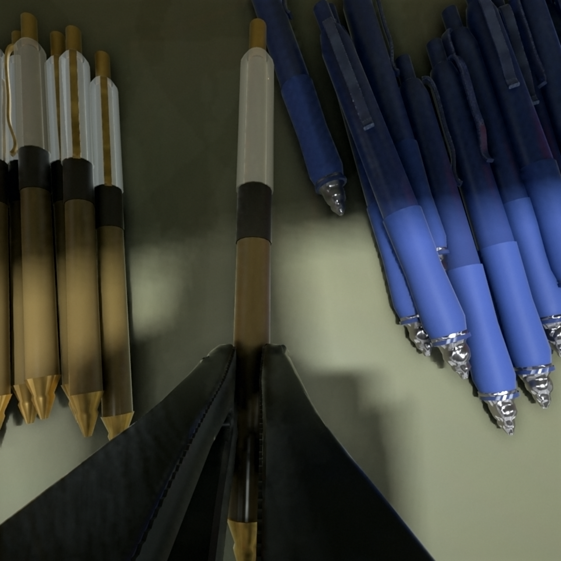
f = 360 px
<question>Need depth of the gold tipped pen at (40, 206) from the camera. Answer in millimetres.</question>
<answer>118 mm</answer>
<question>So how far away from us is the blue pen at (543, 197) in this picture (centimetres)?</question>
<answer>12.3 cm</answer>
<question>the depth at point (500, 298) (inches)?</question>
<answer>4.8 in</answer>
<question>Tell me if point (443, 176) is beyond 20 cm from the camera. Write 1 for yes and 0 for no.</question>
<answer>0</answer>
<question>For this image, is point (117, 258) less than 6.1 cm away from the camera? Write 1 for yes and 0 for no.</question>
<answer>0</answer>
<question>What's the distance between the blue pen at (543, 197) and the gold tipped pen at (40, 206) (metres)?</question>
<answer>0.167 m</answer>
